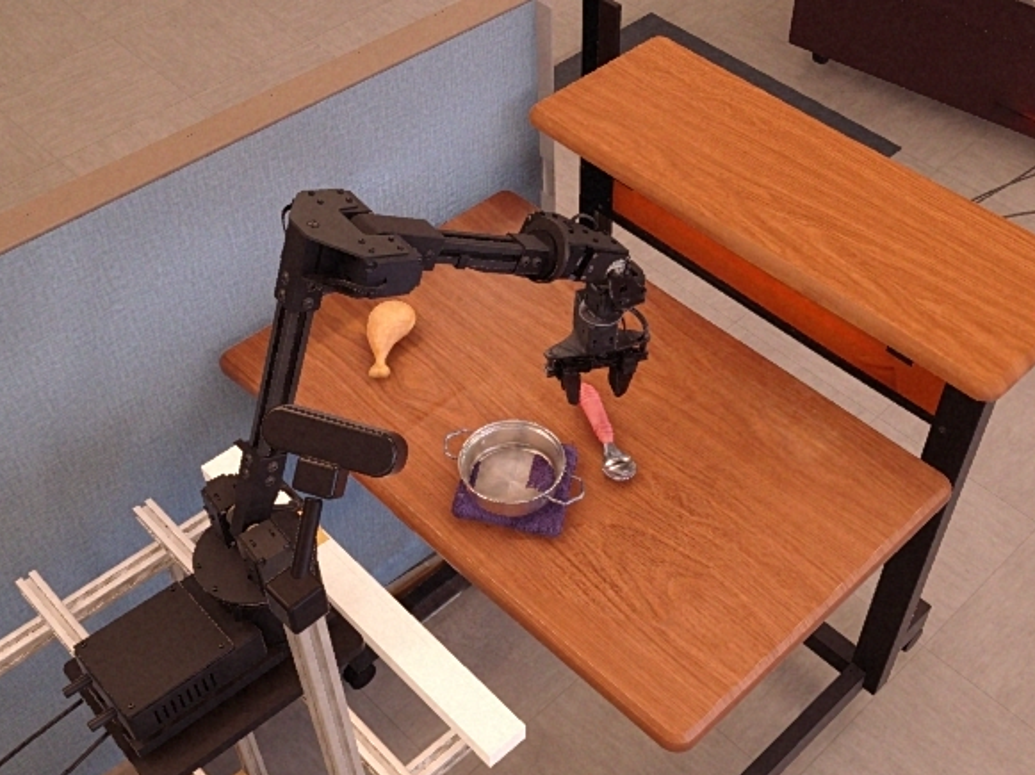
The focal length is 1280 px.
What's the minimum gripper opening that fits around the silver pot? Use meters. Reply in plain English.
Something like 0.10 m.

